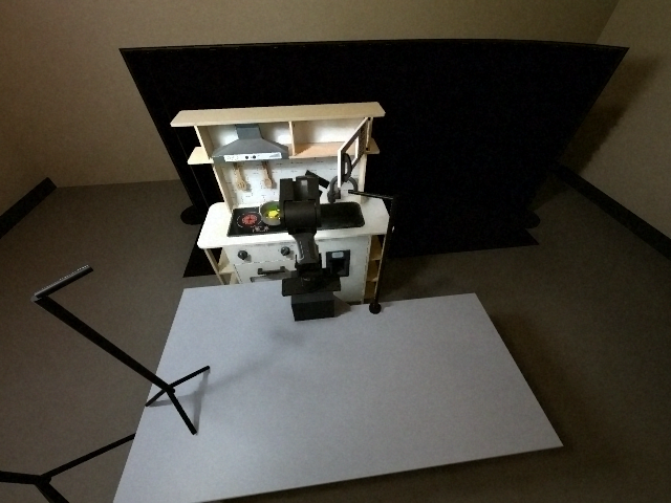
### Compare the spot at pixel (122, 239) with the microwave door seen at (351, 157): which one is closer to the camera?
The microwave door seen at (351, 157), it seems.

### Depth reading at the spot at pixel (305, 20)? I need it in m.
Around 1.75m.

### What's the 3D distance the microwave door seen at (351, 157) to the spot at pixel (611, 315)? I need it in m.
I'd say 1.68m.

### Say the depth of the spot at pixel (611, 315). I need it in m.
Roughly 1.44m.

